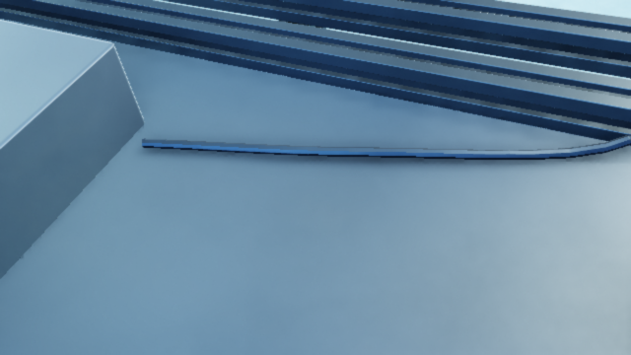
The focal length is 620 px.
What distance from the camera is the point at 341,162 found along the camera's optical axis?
1.337 feet

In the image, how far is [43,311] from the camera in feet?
1.150

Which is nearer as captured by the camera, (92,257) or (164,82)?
(92,257)

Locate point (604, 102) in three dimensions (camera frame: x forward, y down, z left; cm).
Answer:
(38.5, -4.7, -17.9)

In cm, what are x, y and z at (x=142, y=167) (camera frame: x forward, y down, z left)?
(42.5, -0.7, 11.8)

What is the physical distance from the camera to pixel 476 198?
374mm

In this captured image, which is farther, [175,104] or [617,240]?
[175,104]

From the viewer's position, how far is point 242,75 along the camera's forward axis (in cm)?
48.6

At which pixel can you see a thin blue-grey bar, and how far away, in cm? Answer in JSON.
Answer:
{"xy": [155, 143], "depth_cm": 43.1}

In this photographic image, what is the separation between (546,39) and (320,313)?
0.873 ft

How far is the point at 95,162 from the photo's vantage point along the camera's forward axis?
41.7 centimetres

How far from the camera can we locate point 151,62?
0.512 m

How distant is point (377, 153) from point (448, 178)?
48 millimetres

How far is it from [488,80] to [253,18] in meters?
0.195

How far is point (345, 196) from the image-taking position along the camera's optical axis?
38.6 cm

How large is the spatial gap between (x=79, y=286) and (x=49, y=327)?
0.028 meters

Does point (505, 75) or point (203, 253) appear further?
point (505, 75)

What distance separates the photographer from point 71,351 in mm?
330
